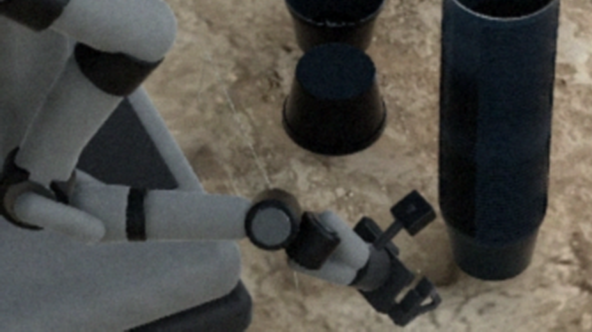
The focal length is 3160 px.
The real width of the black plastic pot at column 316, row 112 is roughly 0.13 metres.
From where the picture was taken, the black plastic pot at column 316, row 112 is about 4.29 metres away.
